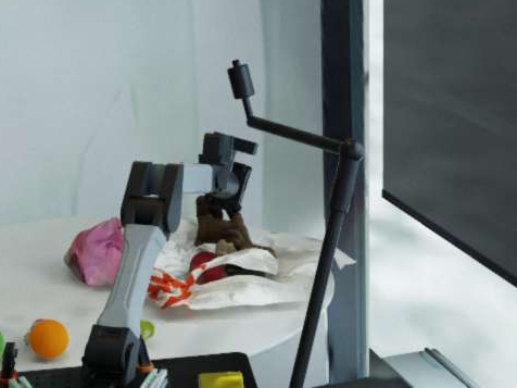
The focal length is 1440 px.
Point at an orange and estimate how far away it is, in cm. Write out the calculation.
Pixel: (49, 338)
Edge pixels: (29, 339), (68, 339)
Size in the image = 68 - 29 = 39 px
Actual size ~ 6.9 cm
Depth = focal length * actual size / size in the image = 1440 * 6.9 / 39 = 254.8 cm
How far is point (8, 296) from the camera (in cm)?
298.0
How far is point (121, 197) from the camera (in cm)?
398.5
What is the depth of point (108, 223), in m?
3.07
